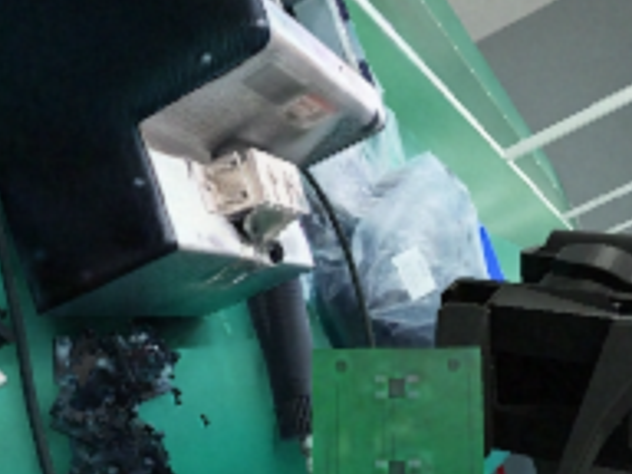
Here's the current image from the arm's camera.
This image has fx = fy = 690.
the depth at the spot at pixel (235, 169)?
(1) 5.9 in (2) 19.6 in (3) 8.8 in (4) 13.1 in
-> 4
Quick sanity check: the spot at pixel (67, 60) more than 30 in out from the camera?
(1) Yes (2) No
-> 2
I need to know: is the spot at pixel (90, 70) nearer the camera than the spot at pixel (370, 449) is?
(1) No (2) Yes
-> 1
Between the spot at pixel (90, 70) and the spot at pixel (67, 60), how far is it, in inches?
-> 0.5 in
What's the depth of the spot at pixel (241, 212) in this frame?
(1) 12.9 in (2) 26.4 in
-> 1
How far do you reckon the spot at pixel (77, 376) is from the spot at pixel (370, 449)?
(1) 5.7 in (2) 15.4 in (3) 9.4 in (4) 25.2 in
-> 3
